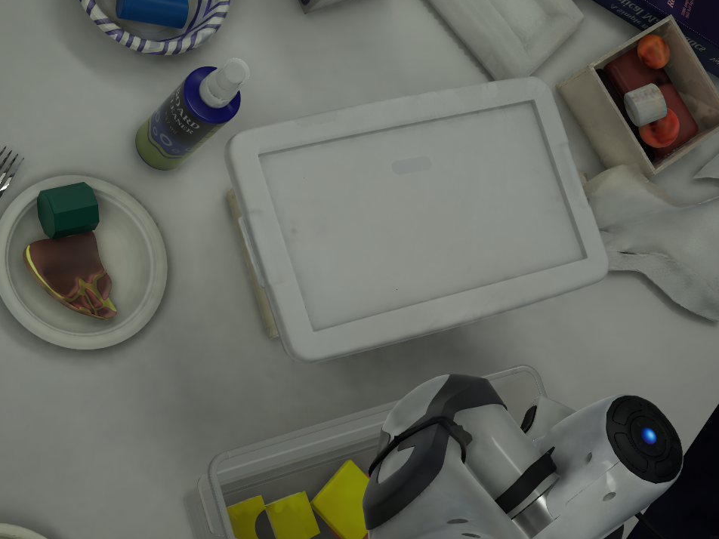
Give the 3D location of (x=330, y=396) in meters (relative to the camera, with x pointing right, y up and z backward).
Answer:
(-0.027, -0.116, -1.383)

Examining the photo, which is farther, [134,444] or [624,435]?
[134,444]

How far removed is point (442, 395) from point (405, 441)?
0.271 ft

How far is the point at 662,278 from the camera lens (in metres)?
1.57

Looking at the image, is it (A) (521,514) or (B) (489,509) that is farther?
(A) (521,514)

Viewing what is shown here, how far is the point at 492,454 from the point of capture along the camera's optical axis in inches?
41.78

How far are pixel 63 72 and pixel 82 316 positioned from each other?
0.729 ft

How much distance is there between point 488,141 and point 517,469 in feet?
1.26

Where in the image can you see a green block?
(57,214)

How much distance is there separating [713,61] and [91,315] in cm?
76.9

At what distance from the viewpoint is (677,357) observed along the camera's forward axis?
1568 millimetres

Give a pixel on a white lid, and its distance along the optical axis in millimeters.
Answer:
[401, 267], 1279 millimeters

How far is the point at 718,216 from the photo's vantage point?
5.323 feet

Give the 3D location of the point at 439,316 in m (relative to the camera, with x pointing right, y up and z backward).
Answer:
(0.068, -0.040, -1.278)

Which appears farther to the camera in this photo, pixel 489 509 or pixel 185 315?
pixel 185 315

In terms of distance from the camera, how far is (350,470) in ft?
4.42

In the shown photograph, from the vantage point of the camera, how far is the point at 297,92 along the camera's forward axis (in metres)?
1.44

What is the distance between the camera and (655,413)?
1097 millimetres

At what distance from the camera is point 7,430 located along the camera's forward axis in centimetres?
124.7
